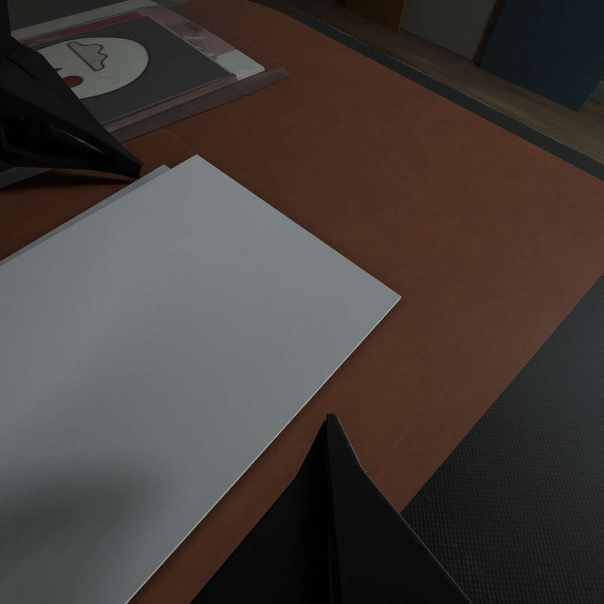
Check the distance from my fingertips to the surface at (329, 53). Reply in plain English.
The surface at (329, 53) is 404 millimeters away.
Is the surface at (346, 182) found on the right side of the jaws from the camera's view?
yep
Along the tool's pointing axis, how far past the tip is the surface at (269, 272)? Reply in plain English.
105 millimeters more.
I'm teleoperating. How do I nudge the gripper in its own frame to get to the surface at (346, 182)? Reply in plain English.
The gripper should go 10 millimeters to the right, 76 millimeters up and 181 millimeters forward.
